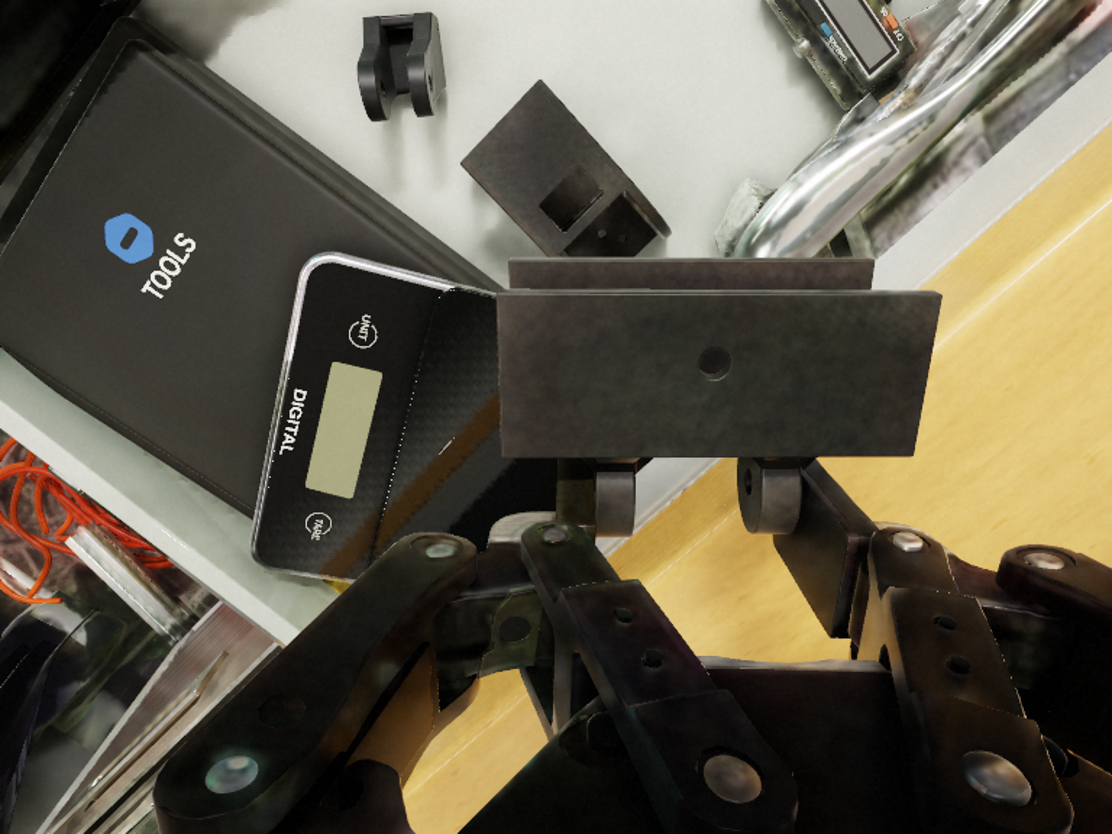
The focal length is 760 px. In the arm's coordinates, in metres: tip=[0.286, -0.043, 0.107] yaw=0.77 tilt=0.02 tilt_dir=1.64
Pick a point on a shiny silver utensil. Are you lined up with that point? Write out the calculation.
Shiny silver utensil: at (846, 188)
Spot straight below the gripper: (613, 333)
Offset right in the image ≈ 0.089 m
Offset up in the image ≈ 0.063 m
Image right, in the arm's axes = (cos(yaw), sin(yaw)) = (cos(0.77), sin(0.77)) = (0.718, 0.696)
Image up, in the arm's axes = (-sin(yaw), cos(yaw)) = (-0.696, 0.718)
Move = offset right × image right + offset up × image up = 0.089 × (0.718, 0.696) + 0.063 × (-0.696, 0.718) = (0.020, 0.107) m
Goal = tip + move = (0.286, -0.043) + (0.020, 0.107) = (0.306, 0.064) m
Length of the move = √(0.020² + 0.107²) = 0.109 m
Lined up (within 0.02 m)? 0.109 ≥ 0.02, so no
